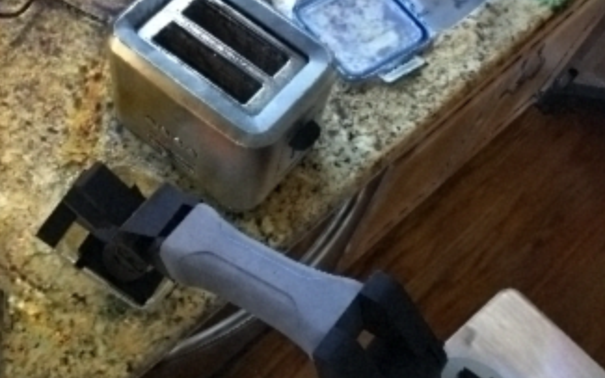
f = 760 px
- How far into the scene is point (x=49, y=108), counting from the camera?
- Approx. 107.5 centimeters.
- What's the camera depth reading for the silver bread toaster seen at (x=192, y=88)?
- Approx. 88.9 centimeters.
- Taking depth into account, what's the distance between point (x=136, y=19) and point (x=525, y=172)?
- Approx. 157.1 centimeters.
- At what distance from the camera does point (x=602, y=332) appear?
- Approx. 205.6 centimeters.
